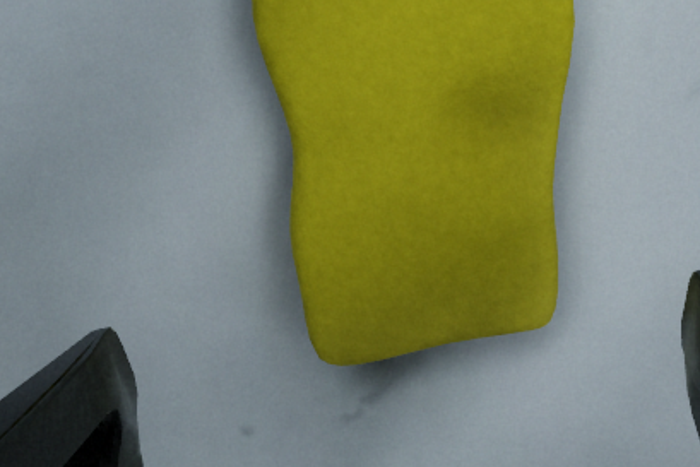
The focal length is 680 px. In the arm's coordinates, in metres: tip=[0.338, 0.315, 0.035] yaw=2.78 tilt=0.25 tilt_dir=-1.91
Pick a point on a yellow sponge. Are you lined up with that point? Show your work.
Yellow sponge: pixel (449, 231)
Spot straight below the gripper: (389, 232)
Error right in the picture ≈ 0.012 m
Error up in the picture ≈ -0.002 m
Picture right, in the arm's axes = (cos(yaw), sin(yaw)) = (cos(2.78), sin(2.78)) = (-0.935, 0.354)
Picture up, in the arm's axes = (-sin(yaw), cos(yaw)) = (-0.354, -0.935)
Move = error right × picture right + error up × picture up = 0.012 × (-0.935, 0.354) + (-0.002) × (-0.354, -0.935) = (-0.011, 0.006) m
Target = tip + move = (0.338, 0.315) + (-0.011, 0.006) = (0.327, 0.321) m
Distance to move = √((-0.011)² + 0.006²) = 0.013 m
Lined up (within 0.02 m)? 0.013 < 0.02, so yes
